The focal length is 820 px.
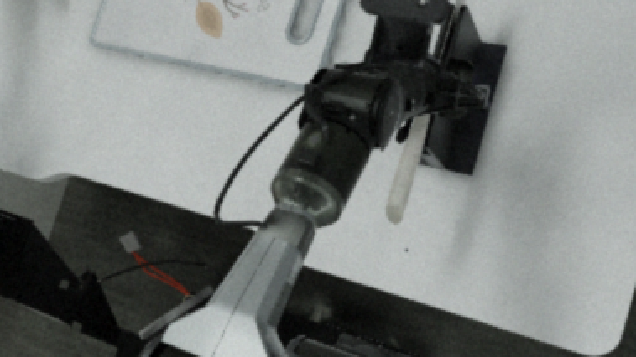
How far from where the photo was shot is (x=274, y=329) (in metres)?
0.552

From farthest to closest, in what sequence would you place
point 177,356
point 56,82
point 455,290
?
point 56,82, point 455,290, point 177,356

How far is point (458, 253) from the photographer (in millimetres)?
959

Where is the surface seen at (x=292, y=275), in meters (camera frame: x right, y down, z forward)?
(-0.017, 0.067, 0.569)

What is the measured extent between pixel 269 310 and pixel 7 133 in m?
0.805

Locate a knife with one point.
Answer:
(400, 205)

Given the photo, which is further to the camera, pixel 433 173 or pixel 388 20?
pixel 433 173

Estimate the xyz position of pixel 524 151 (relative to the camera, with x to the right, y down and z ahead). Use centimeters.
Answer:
(23.3, -3.0, 96.0)

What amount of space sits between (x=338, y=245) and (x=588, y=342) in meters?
0.296

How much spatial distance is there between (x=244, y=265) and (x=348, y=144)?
0.120 meters

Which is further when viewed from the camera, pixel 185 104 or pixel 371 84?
pixel 185 104

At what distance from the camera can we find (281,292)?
1.814ft

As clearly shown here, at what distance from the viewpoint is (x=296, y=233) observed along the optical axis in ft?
1.885

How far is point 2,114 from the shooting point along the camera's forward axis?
3.981 ft

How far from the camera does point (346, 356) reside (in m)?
0.796

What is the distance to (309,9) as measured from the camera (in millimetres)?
1084

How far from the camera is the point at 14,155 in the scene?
1.191 m

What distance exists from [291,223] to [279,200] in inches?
0.98

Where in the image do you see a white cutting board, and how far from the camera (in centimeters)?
(210, 0), 112.2 centimeters
